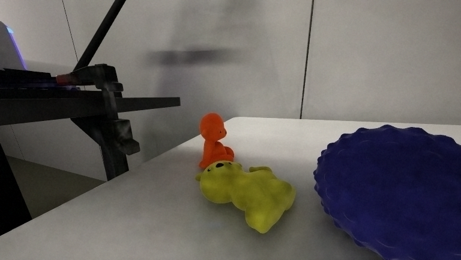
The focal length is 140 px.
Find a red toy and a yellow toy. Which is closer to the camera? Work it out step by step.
Red toy: at (207, 123), depth: about 19.6 cm
Yellow toy: at (256, 198), depth: about 10.4 cm
Depths: 10.4 < 19.6
Closer: yellow toy
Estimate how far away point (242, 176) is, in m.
0.124
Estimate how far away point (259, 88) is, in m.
0.666
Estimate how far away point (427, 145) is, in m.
0.071
